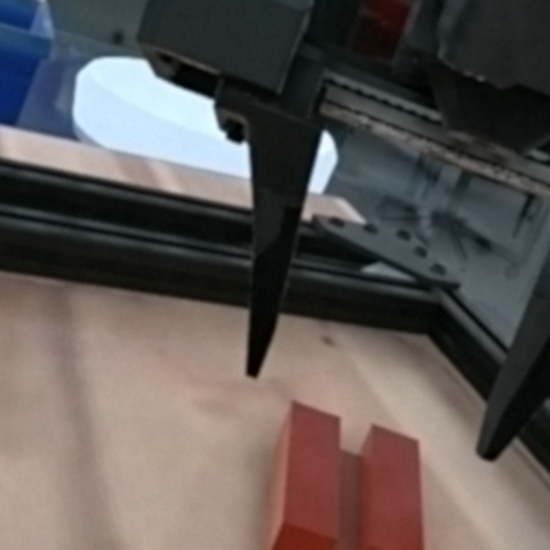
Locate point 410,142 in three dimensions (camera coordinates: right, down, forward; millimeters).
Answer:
(38, -37, 263)

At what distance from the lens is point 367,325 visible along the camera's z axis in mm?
415

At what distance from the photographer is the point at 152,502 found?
0.837 feet

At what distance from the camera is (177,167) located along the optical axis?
544mm

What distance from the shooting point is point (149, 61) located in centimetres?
26.0

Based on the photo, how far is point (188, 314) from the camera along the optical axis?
371mm

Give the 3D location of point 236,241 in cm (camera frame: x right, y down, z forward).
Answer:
(-1.8, -1.6, 44.4)

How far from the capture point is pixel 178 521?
25.1cm

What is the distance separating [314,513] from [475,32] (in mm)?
128

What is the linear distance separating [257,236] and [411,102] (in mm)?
54

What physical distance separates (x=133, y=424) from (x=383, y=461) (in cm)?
7.9

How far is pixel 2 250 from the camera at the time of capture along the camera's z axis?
0.354 meters

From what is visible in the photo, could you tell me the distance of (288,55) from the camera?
0.233 m

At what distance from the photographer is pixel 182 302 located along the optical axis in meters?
0.380

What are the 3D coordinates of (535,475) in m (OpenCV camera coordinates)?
(0.098, 0.076, 0.339)
